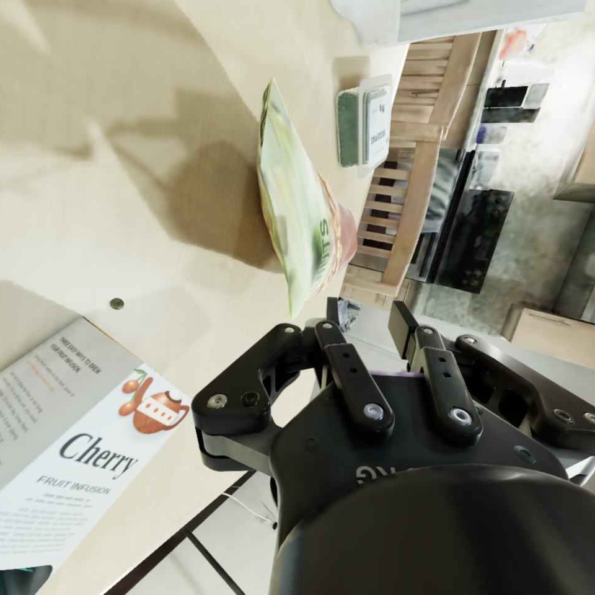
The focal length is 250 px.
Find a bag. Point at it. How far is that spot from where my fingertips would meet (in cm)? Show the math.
Where the fingertips would meet: pixel (363, 311), depth ≈ 17.2 cm
Bag: pixel (314, 228), depth ≈ 22.5 cm
Forward = object depth - fingertip depth = 22.5 - 17.2 = 5.3 cm
Right of the fingertips ≈ -3.5 cm
Down from the fingertips ≈ -7.2 cm
Total distance = √(forward² + right² + down²) = √(5.3² + (-3.5)² + (-7.2)²) = 9.6 cm
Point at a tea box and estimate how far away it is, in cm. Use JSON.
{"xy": [46, 483], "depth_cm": 12.7}
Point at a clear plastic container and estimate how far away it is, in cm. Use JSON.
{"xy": [364, 128], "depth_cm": 38.9}
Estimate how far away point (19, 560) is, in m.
0.125
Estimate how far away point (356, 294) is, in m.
1.786
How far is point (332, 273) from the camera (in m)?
0.363
